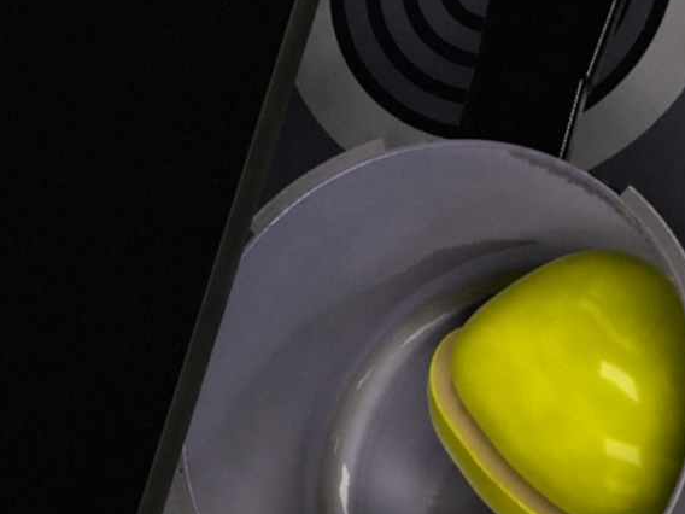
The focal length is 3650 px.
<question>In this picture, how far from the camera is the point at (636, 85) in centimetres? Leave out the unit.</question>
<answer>89.4</answer>
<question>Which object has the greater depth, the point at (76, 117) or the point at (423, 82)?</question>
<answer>point at (423, 82)</answer>
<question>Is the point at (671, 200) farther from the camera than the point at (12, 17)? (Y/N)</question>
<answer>Y.</answer>
